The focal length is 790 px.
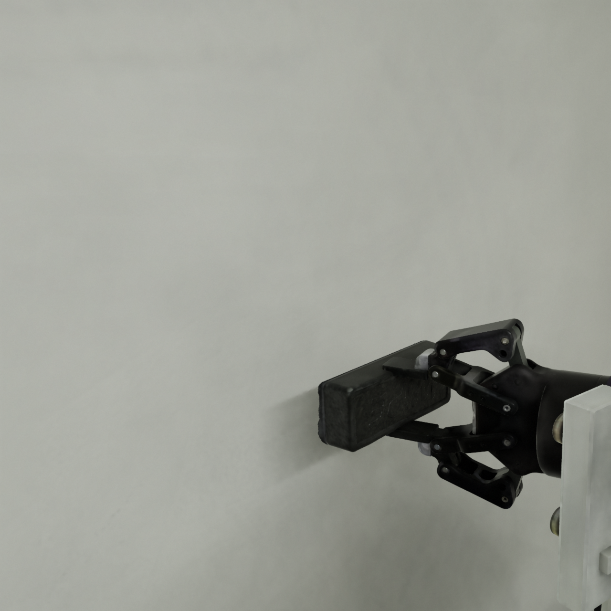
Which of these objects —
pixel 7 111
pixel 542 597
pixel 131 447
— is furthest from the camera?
pixel 542 597

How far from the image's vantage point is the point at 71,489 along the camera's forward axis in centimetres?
53.5

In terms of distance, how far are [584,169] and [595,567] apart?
0.593 m

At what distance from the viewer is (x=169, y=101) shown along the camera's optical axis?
1.738ft

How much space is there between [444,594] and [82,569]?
1.618ft

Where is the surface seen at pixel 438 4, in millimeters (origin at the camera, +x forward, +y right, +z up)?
(700, 118, 267)

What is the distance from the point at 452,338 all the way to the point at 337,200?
167mm

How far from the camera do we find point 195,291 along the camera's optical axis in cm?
57.5

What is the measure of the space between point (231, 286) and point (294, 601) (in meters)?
0.313

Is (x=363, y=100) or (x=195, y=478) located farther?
(x=363, y=100)

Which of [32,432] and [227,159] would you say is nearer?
[32,432]

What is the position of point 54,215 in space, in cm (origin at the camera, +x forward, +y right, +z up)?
(48.8, -15.6, 5.6)

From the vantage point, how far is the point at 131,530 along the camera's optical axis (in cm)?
57.7

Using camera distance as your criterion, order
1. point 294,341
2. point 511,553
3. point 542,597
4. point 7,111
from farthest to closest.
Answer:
point 542,597 → point 511,553 → point 294,341 → point 7,111

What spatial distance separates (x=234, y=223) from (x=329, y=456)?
0.810 feet

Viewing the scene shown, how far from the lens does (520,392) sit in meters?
0.548

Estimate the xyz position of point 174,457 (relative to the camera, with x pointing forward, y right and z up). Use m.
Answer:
(0.591, -0.098, -0.114)

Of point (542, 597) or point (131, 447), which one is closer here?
point (131, 447)

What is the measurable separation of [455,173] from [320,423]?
30.8 cm

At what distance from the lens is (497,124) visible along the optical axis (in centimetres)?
79.7

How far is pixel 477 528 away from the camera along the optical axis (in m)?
0.926

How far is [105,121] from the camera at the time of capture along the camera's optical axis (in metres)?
0.500

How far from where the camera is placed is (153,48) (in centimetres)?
51.4
